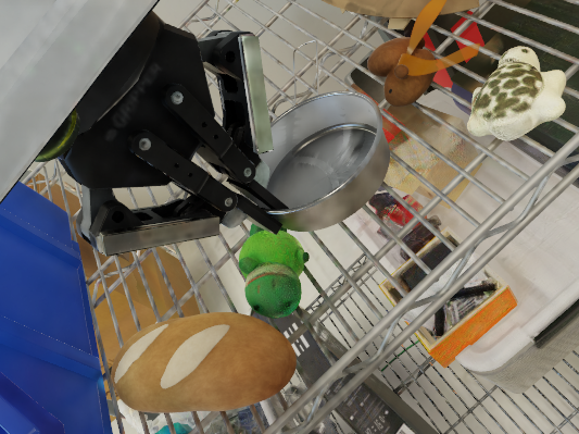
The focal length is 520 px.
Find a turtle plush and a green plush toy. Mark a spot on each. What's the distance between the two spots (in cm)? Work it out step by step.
Turtle plush: at (530, 103), depth ≈ 30.0 cm
Green plush toy: at (284, 265), depth ≈ 34.4 cm
Difference across the image ≈ 17.5 cm
Depth difference = 34.4 - 30.0 = 4.4 cm
Straight-line distance = √(difference across the image² + depth difference²) = √(17.5² + 4.4²) = 18.0 cm
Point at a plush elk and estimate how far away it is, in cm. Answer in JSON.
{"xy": [399, 65], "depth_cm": 36.6}
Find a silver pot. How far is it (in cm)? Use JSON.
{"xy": [339, 140], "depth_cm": 35.2}
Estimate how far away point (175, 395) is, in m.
0.305
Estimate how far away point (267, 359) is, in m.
0.301
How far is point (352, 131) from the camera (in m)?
0.352
